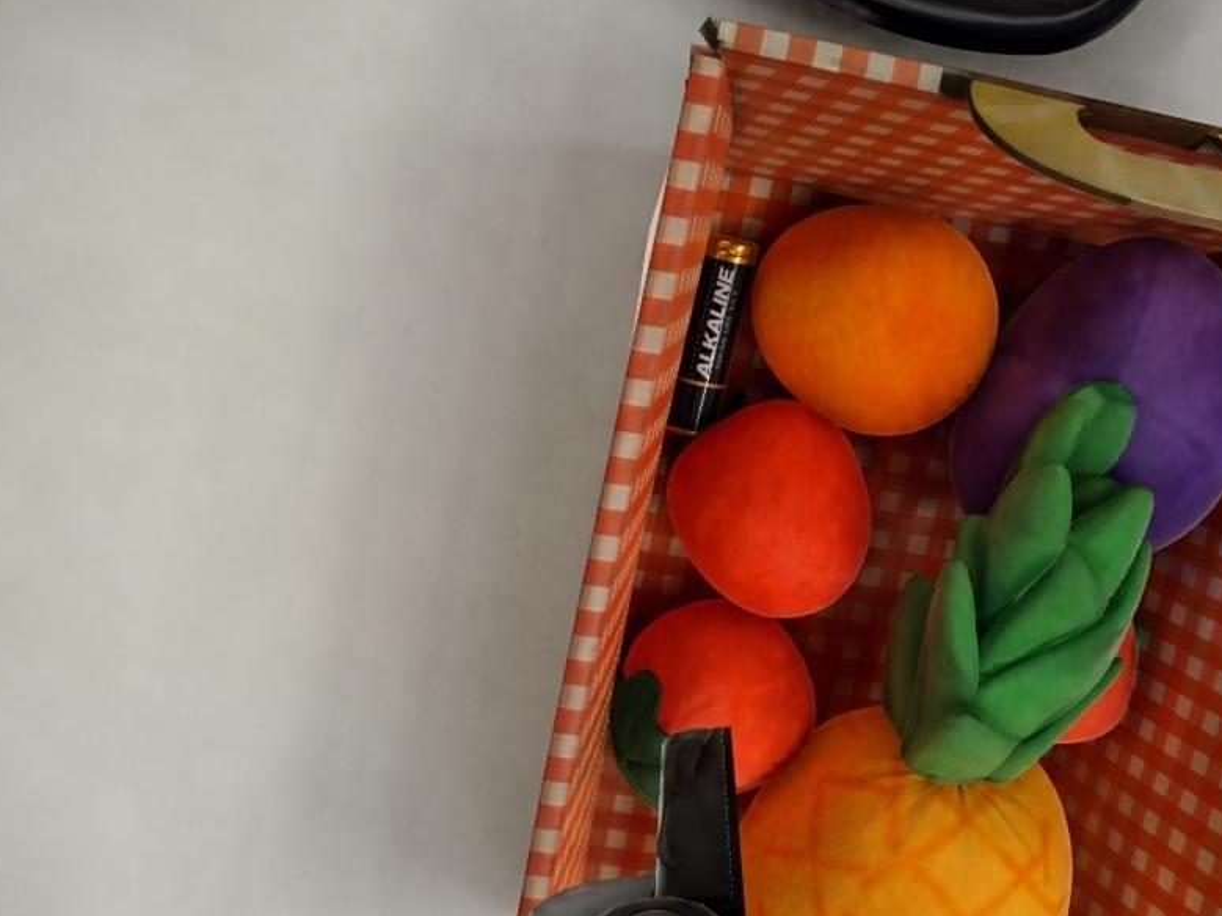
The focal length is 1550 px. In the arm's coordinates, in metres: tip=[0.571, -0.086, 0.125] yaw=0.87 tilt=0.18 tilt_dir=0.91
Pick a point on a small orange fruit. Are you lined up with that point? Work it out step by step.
Small orange fruit: pixel (905, 347)
Going straight down, the gripper lands at: (671, 400)
Gap right in the image ≈ 0.050 m
Gap up in the image ≈ 0.013 m
Image right, in the arm's axes = (cos(yaw), sin(yaw)) = (cos(0.87), sin(0.87)) = (0.645, 0.764)
Image up, in the arm's axes = (-sin(yaw), cos(yaw)) = (-0.764, 0.645)
Move = gap right · image right + gap up · image up = 0.050 · (0.645, 0.764) + 0.013 · (-0.764, 0.645) = (0.022, 0.047) m
New position = tip + move = (0.571, -0.086) + (0.022, 0.047) = (0.593, -0.039) m
Distance to move = √(0.022² + 0.047²) = 0.052 m
Lined up (within 0.02 m)? 0.052 ≥ 0.02, so no
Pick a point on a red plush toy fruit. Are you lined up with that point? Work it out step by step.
Red plush toy fruit: pixel (797, 518)
Going straight down, the gripper lands at: (671, 400)
Gap right in the image ≈ 0.022 m
Gap up in the image ≈ -0.023 m
Image right, in the arm's axes = (cos(yaw), sin(yaw)) = (cos(0.87), sin(0.87)) = (0.645, 0.764)
Image up, in the arm's axes = (-sin(yaw), cos(yaw)) = (-0.764, 0.645)
Move = gap right · image right + gap up · image up = 0.022 · (0.645, 0.764) + (-0.023) · (-0.764, 0.645) = (0.032, 0.002) m
New position = tip + move = (0.571, -0.086) + (0.032, 0.002) = (0.603, -0.084) m
Distance to move = √(0.032² + 0.002²) = 0.032 m
Lined up (within 0.02 m)? 0.032 ≥ 0.02, so no
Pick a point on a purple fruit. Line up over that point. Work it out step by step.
Purple fruit: pixel (1141, 396)
Going straight down, the gripper lands at: (671, 400)
Gap right in the image ≈ 0.097 m
Gap up in the image ≈ 0.001 m
Image right, in the arm's axes = (cos(yaw), sin(yaw)) = (cos(0.87), sin(0.87)) = (0.645, 0.764)
Image up, in the arm's axes = (-sin(yaw), cos(yaw)) = (-0.764, 0.645)
Move = gap right · image right + gap up · image up = 0.097 · (0.645, 0.764) + 0.001 · (-0.764, 0.645) = (0.062, 0.075) m
New position = tip + move = (0.571, -0.086) + (0.062, 0.075) = (0.633, -0.011) m
Distance to move = √(0.062² + 0.075²) = 0.097 m
Already lined up (within 0.02 m)? 0.097 ≥ 0.02, so no
